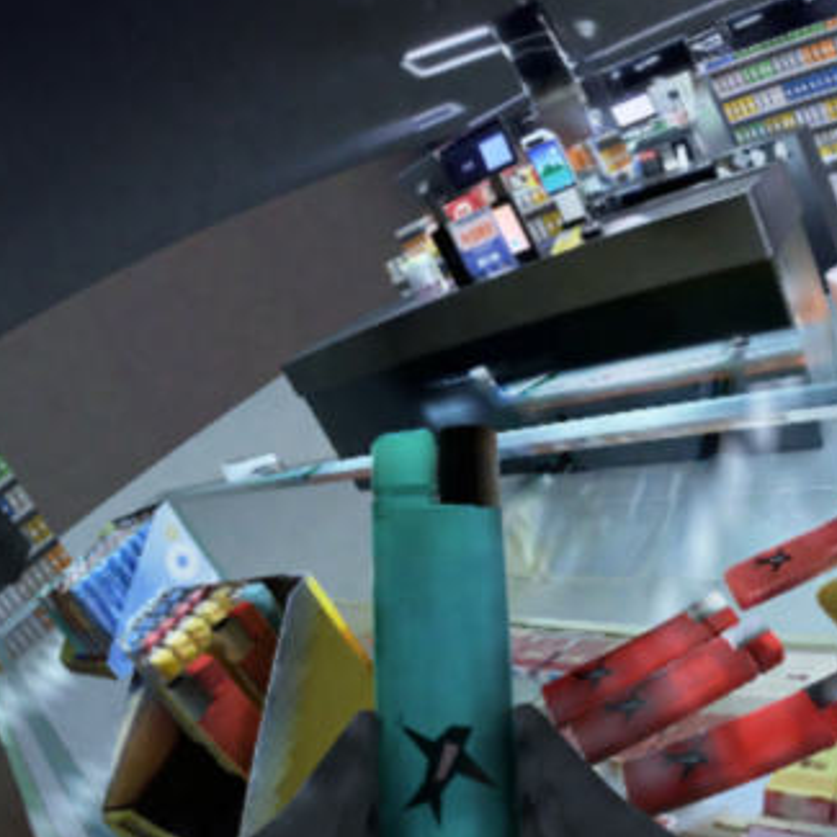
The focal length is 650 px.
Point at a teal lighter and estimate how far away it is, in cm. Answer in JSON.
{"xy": [457, 627], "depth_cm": 10.5}
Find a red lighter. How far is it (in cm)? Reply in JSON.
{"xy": [665, 634], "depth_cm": 23.5}
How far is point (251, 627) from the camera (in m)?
0.26
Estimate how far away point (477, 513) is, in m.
0.11
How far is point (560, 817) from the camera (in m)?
0.07
